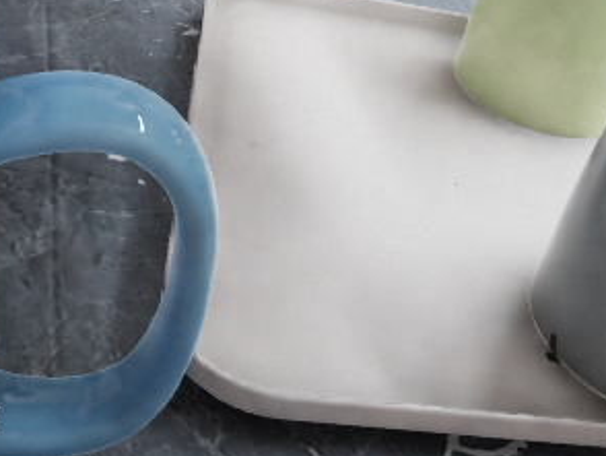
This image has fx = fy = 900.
Of point (293, 242) and point (559, 71), the camera is farther from point (559, 71).
The distance from the camera to point (231, 234) minus the distance to point (209, 209) comes out to 0.131 m.
In the comparison between point (192, 23) and point (15, 296), the closer to the camera is point (15, 296).
The z-distance from the camera to point (318, 170) is 0.333 m.
The Euclidean distance from point (318, 170) to point (293, 242) measures 0.046 m.
